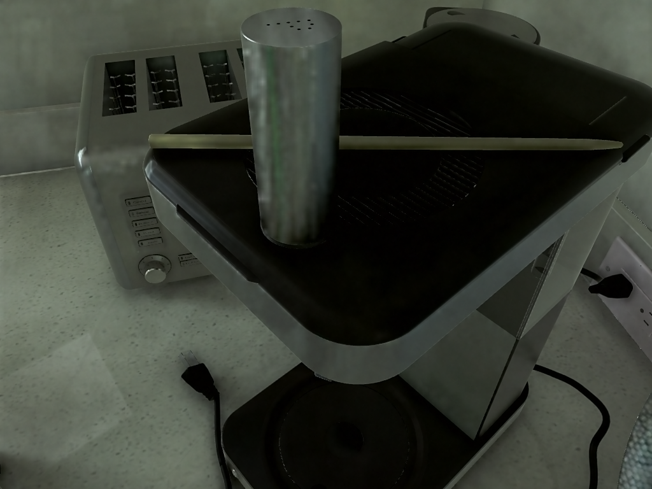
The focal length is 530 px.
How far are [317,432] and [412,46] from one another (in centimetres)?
33.3

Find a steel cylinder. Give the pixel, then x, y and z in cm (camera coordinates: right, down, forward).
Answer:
(295,74), at (-0.9, -5.1, 16.0)

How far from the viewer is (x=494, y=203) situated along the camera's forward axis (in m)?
0.232

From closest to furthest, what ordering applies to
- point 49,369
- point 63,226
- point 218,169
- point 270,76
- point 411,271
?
point 270,76 < point 411,271 < point 218,169 < point 49,369 < point 63,226

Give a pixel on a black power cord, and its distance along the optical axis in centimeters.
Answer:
(191,377), 53.3 centimeters

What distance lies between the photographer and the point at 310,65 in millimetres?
159

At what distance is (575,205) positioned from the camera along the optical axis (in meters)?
0.257

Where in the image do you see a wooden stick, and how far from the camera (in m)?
[393, 143], 0.257 m

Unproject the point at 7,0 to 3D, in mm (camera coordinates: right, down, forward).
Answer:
(-399, -306, 668)

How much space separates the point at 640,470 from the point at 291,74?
1.350 feet

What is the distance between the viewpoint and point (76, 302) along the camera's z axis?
63.5cm

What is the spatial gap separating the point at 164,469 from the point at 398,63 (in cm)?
40.6

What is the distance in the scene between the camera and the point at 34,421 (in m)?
0.525

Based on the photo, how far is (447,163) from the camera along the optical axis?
0.839 ft

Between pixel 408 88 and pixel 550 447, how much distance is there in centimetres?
38.5

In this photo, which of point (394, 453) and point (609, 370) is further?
point (609, 370)

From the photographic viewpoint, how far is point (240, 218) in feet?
0.743

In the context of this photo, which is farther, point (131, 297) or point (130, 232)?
point (131, 297)

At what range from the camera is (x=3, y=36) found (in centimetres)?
69.5

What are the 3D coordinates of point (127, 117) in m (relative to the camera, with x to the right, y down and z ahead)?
(-0.210, -0.134, 0.563)
